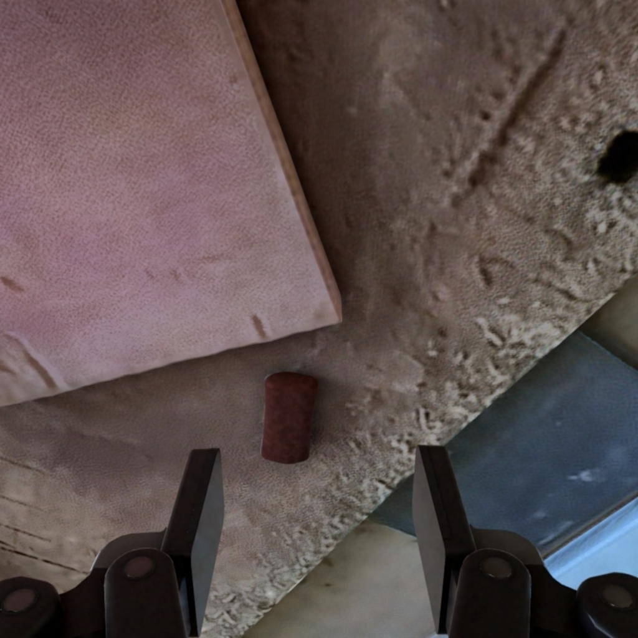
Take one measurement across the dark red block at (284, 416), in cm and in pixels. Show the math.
True span ~ 1.8 cm
Edge pixels: (264, 414), (311, 420)
Span in pixels = sqrt((311 - 264)**2 + (420 - 414)**2) = 47 px
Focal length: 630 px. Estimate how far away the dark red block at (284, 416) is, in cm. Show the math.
Distance = focal length * true span / span in pixels = 630 * 1.8 / 47 = 24.1 cm
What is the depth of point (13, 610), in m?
0.10
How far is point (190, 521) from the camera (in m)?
0.13
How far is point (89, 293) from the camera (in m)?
0.20
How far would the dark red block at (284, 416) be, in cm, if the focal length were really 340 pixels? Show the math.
Distance = focal length * true span / span in pixels = 340 * 1.8 / 47 = 13.0 cm
